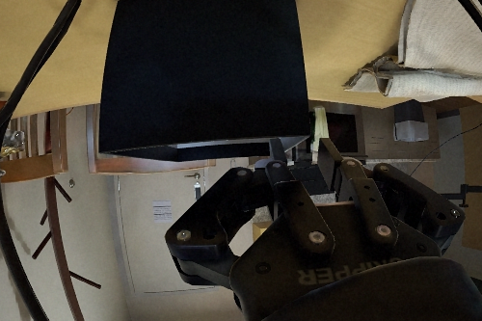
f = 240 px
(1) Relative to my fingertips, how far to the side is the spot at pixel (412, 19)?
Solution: right by 93mm
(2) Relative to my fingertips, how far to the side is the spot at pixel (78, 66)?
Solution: left by 219mm
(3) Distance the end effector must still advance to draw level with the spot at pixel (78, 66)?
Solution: 75mm
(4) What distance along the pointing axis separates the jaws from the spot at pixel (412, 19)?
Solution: 22mm
